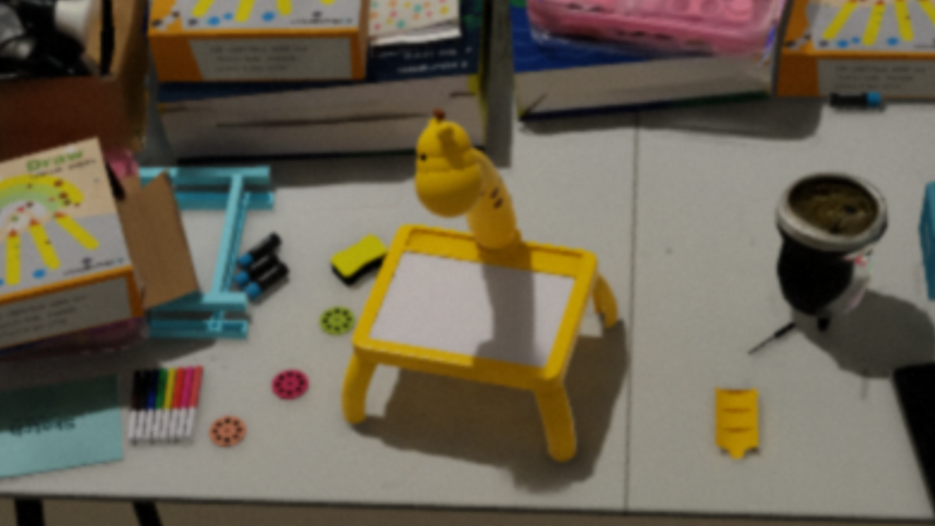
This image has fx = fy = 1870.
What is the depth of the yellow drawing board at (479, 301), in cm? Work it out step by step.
Real span: about 18.8 cm
Endpoints: (375, 283), (583, 319)
Span in pixels = sqrt((583 - 375)^2 + (319 - 283)^2) = 211 px
Depth = focal length * real span / span in pixels = 1870 * 18.8 / 211 = 166.6 cm
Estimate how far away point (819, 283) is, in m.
1.63
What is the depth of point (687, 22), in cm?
177.6
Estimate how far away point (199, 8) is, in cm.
179.9
